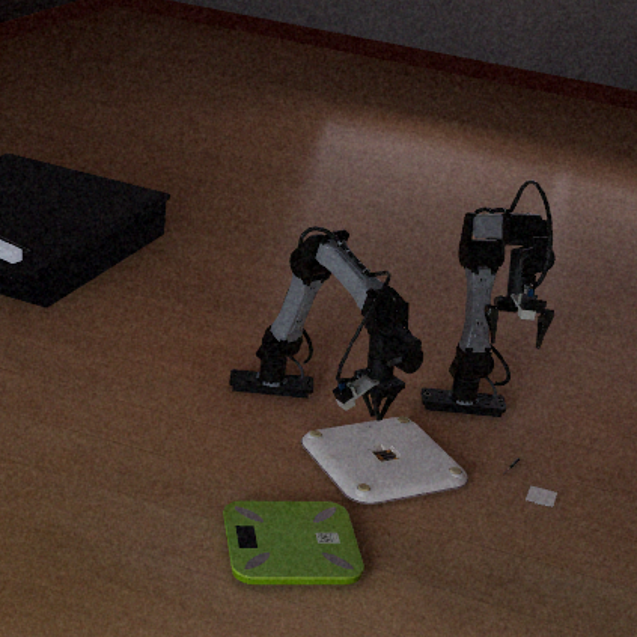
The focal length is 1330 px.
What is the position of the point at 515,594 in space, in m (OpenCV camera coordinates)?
(0.375, 0.524, 2.550)

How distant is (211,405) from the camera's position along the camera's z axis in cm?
307.6

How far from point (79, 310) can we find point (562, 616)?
154.8 cm

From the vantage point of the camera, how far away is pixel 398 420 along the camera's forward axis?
306.1 centimetres

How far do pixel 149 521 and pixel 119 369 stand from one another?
2.095ft

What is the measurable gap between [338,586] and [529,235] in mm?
847

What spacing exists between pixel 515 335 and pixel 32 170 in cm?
152.9

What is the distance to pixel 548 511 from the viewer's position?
2.826 m

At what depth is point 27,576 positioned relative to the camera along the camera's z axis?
243.2 centimetres

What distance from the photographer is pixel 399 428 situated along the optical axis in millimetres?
3032

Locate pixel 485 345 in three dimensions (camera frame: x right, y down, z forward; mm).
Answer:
(387, 63, 3096)

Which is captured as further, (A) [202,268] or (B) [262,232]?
(B) [262,232]

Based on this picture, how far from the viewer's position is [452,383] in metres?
3.306

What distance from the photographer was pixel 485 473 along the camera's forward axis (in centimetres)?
293.6

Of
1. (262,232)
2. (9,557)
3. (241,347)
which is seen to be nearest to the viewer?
(9,557)

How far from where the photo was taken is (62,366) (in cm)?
317.0

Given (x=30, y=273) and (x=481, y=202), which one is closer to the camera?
(x=30, y=273)

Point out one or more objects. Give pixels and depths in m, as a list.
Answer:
- white bathroom scale (363, 487): 2.785 m
- green bathroom scale (300, 554): 2.544 m
- low black furniture (30, 195): 3.805 m
